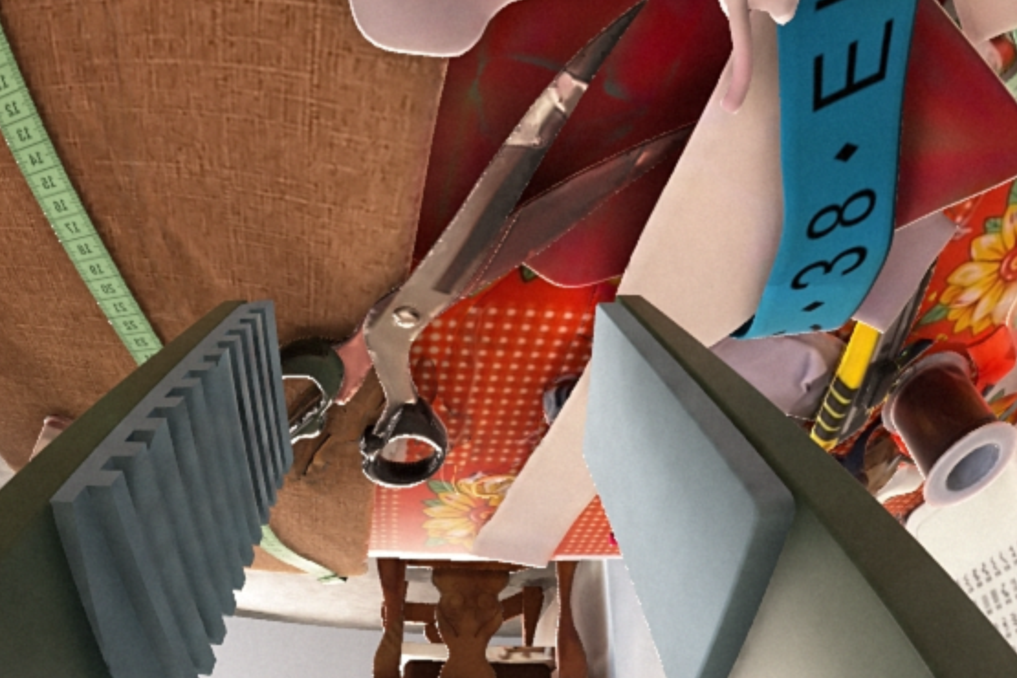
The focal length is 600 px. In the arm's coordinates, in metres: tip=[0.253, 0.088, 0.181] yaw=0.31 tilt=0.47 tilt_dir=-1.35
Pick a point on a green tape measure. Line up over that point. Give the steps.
Green tape measure: at (83, 253)
Spot straight below the gripper: (452, 65)
Gap right in the image ≈ -0.134 m
Gap up in the image ≈ -0.052 m
Image right, in the arm's axes = (cos(yaw), sin(yaw)) = (cos(0.31), sin(0.31)) = (0.952, 0.305)
Image up, in the arm's axes = (-sin(yaw), cos(yaw)) = (-0.305, 0.952)
Move = gap right * image right + gap up * image up = -0.134 * (0.952, 0.305) + (-0.052) * (-0.305, 0.952) = (-0.112, -0.090) m
Goal = tip + move = (0.253, 0.088) + (-0.112, -0.090) = (0.141, -0.002) m
Distance to move = sqrt((-0.112)^2 + (-0.090)^2) = 0.144 m
Lined up already (within 0.02 m)? 0.144 >= 0.02, so no
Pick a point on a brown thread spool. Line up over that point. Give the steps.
Brown thread spool: at (950, 424)
Spot straight below the gripper: (452, 65)
Gap right in the image ≈ 0.233 m
Gap up in the image ≈ -0.110 m
Image right, in the arm's axes = (cos(yaw), sin(yaw)) = (cos(0.31), sin(0.31)) = (0.952, 0.305)
Image up, in the arm's axes = (-sin(yaw), cos(yaw)) = (-0.305, 0.952)
Move = gap right * image right + gap up * image up = 0.233 * (0.952, 0.305) + (-0.110) * (-0.305, 0.952) = (0.255, -0.034) m
Goal = tip + move = (0.253, 0.088) + (0.255, -0.034) = (0.508, 0.054) m
Distance to move = sqrt(0.255^2 + (-0.034)^2) = 0.257 m
Lined up already (within 0.02 m)? 0.257 >= 0.02, so no
